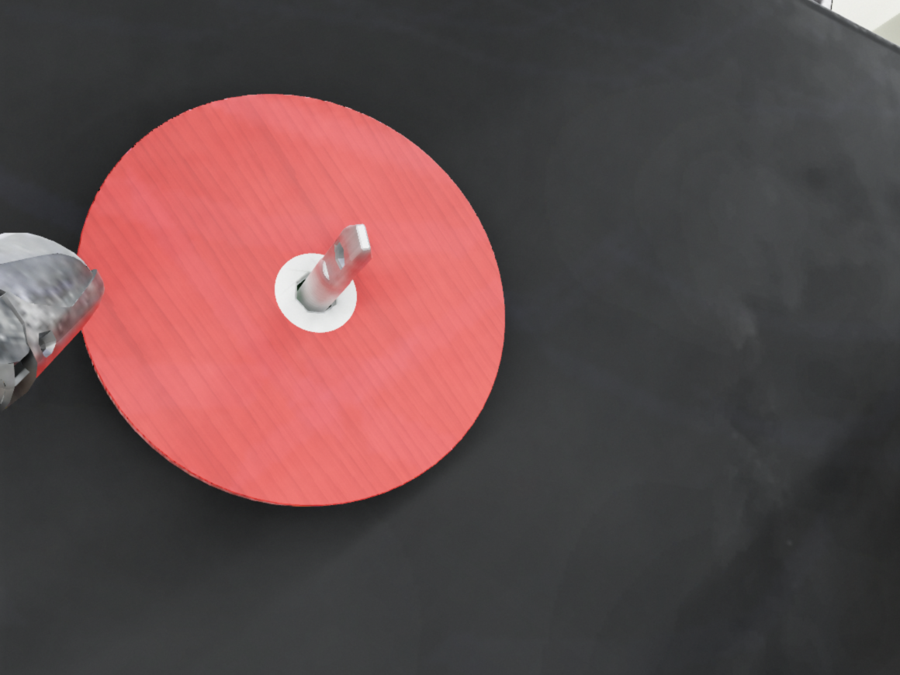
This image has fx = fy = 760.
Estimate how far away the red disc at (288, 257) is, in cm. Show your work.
True size ≈ 12.3 cm
Edge pixels: (279, 94), (304, 506)
Size in the image = √((304 - 279)² + (506 - 94)²) = 413 px
Depth = focal length · true size / size in the image = 760 · 12.3 / 413 = 22.6 cm
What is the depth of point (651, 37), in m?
0.368
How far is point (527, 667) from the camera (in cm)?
28.4
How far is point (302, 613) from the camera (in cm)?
25.2
